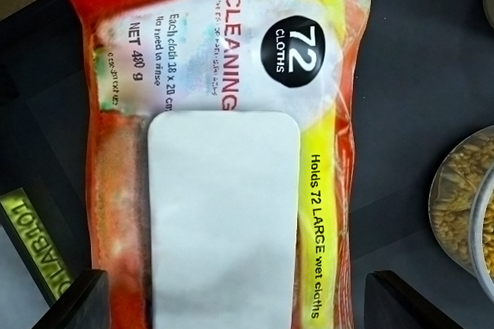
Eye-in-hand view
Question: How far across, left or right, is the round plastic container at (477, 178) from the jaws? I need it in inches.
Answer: Compared with the fingertips, the round plastic container at (477, 178) sits off to the side by 5 in to the right.

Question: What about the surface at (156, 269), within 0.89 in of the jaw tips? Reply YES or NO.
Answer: NO

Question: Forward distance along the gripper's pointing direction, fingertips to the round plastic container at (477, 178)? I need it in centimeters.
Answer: The fingertips would draw even with the round plastic container at (477, 178) after a forward move of 4 cm.

